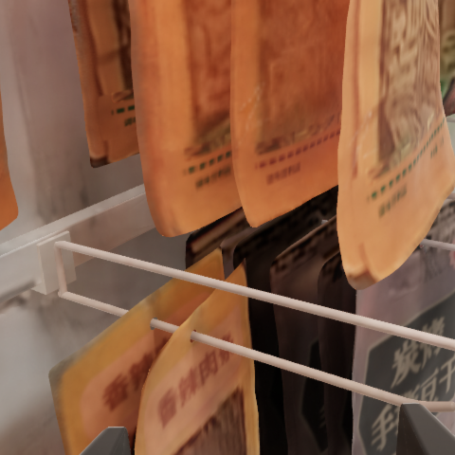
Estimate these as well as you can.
- Tell me the gap between the fingertips and the orange packet near (381,149).
Options: 11.8 cm | 35.6 cm | 17.1 cm | 24.6 cm
- 24.6 cm
- Estimate the distance between the fingertips and point (296,114).
Options: 29.4 cm | 11.9 cm | 18.7 cm | 7.6 cm
- 29.4 cm
- How much reach is still needed along the approach axis to get level with point (310,112)?
Options: 18.2 cm | 29.8 cm | 11.1 cm | 6.8 cm
- 29.8 cm
